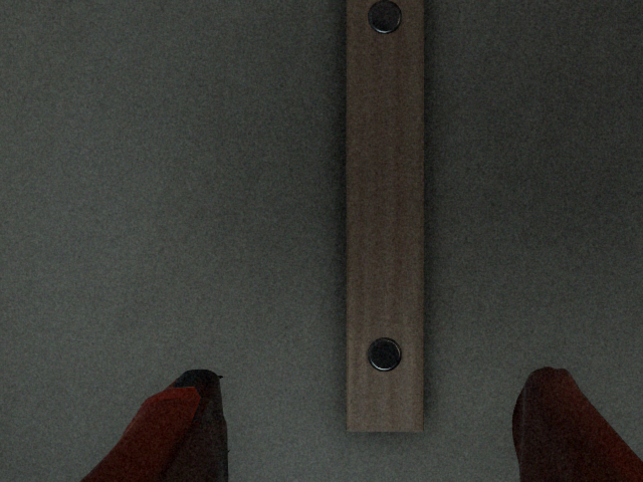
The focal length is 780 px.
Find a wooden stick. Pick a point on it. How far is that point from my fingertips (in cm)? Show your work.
Where the fingertips would meet: pixel (373, 410), depth ≈ 12.9 cm
Wooden stick: pixel (395, 234), depth ≈ 17.1 cm
Ahead = object depth - fingertip depth = 17.1 - 12.9 = 4.2 cm
Right of the fingertips ≈ 0.4 cm
Down from the fingertips ≈ -2.9 cm
Distance = √(ahead² + right² + down²) = √(4.2² + 0.4² + (-2.9)²) = 5.1 cm
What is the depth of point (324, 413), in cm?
17.7
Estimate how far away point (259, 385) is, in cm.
17.7
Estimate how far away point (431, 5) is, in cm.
17.7
